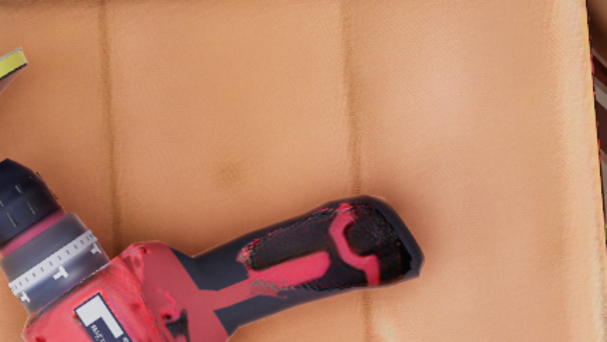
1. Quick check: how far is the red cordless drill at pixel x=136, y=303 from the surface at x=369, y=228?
Close to 0.4 ft.
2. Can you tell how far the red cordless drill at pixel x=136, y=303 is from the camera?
About 6.9 ft from the camera.
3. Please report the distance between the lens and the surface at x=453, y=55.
The depth is 7.2 ft.
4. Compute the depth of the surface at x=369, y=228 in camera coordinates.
That's 7.0 ft.
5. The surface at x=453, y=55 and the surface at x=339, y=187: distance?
~0.3 ft
